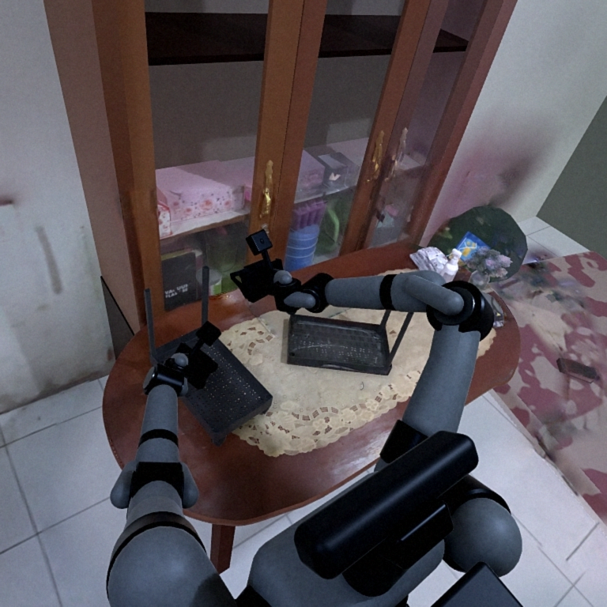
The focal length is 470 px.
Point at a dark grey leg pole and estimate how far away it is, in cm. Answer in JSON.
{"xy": [147, 301], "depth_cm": 100.4}
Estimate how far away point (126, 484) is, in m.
0.638
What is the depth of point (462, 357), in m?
0.675
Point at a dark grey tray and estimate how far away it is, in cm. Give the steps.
Pixel: (360, 350)
Edges: (287, 338), (389, 350)
Span in pixels = √((389 − 287)² + (350 − 338)²) = 103 px
Real span ≈ 29.1 cm
Depth = focal length × real span / span in pixels = 470 × 29.1 / 103 = 132.8 cm
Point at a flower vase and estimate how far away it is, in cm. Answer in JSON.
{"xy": [492, 267], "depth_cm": 148.1}
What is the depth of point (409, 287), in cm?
74.3
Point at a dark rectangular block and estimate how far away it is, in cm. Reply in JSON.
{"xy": [590, 372], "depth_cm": 212.6}
